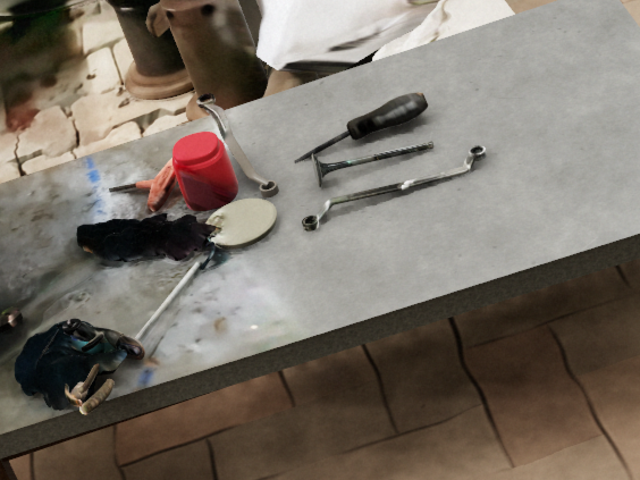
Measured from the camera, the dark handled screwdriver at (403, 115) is 2.21 m away.
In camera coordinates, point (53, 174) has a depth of 2.36 m.
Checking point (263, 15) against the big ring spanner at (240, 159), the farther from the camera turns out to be point (263, 15).
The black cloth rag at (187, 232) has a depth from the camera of 2.15 m.
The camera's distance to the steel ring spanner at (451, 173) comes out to 2.13 m.
